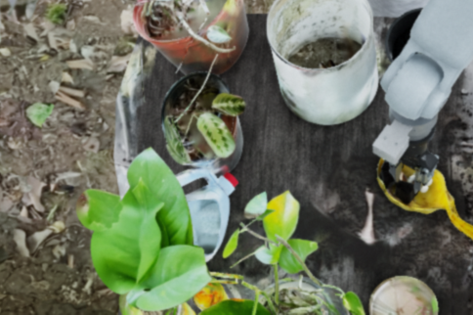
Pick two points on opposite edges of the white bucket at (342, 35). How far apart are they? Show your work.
Actual size ≈ 17.4 cm
Edges: (272, 55), (375, 46)
Apparent size = √((375 − 272)² + (55 − 46)²) = 103 px
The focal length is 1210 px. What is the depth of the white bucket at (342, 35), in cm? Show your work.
Distance from the camera = focal length × actual size ÷ apparent size = 1210 × 17.4 ÷ 103 = 204.4 cm
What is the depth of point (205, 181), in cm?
216.3
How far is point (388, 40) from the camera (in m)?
2.122
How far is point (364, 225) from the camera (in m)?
2.077
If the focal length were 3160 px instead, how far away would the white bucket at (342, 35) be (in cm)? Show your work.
Distance from the camera = focal length × actual size ÷ apparent size = 3160 × 17.4 ÷ 103 = 533.8 cm
